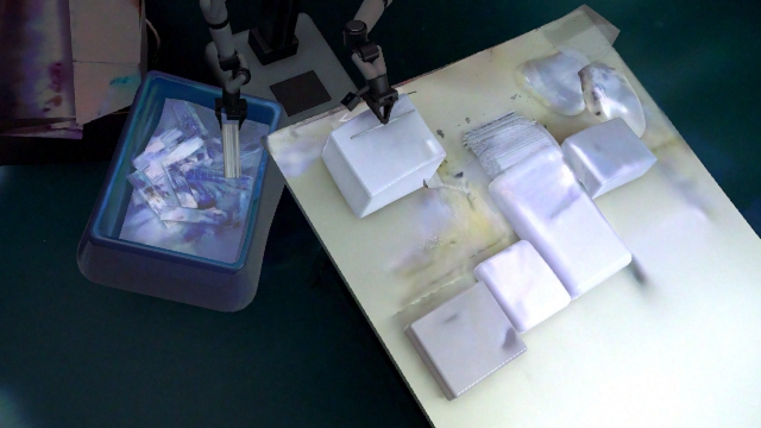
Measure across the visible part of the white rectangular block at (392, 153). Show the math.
Actual size: about 30.4 cm
Edge pixels: (336, 184), (431, 133)
Apparent size = sqrt((431 - 336)^2 + (184 - 133)^2) = 108 px
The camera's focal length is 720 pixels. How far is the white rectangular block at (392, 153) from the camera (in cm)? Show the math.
Distance from the camera = focal length * actual size / apparent size = 720 * 30.4 / 108 = 202.7 cm
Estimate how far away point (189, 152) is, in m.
2.374
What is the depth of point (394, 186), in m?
1.954
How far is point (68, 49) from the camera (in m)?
2.520
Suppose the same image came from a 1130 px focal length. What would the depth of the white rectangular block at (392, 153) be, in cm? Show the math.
Distance from the camera = focal length * actual size / apparent size = 1130 * 30.4 / 108 = 318.1 cm
